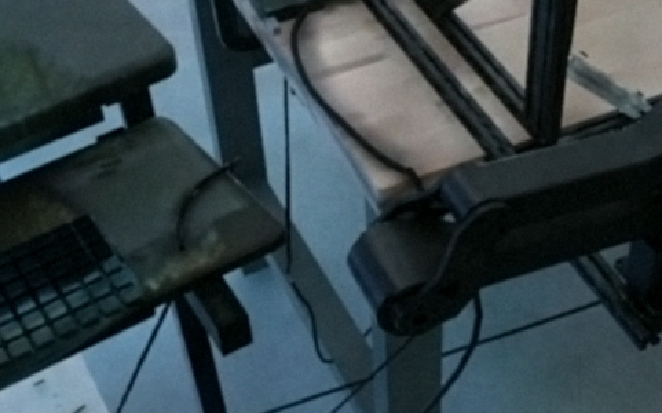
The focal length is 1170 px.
the surface at (470, 123) depth estimate:
117 cm.
the surface at (509, 314) → the surface at (470, 123) length:
94 cm.
the surface at (460, 76) depth beyond the surface at (436, 289):
43 cm.
the surface at (636, 70) distance from lens:
124 cm.
the surface at (509, 314) depth:
205 cm.
